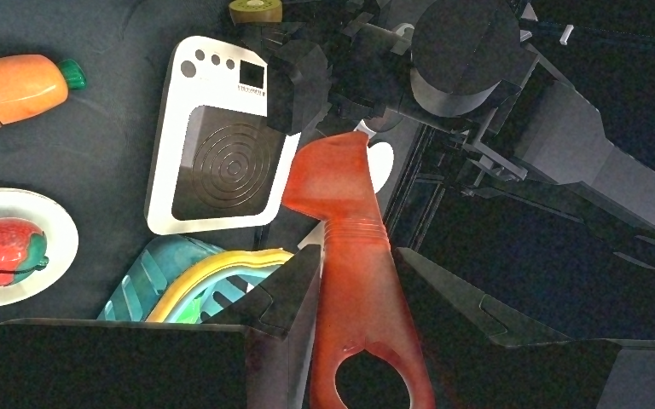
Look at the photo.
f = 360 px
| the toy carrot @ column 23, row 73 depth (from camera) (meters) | 0.223 |
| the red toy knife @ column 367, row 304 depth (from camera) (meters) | 0.091 |
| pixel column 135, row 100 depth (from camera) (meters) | 0.305 |
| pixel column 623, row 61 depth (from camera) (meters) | 0.624 |
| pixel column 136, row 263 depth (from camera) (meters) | 0.357 |
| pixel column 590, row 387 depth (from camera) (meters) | 0.039 |
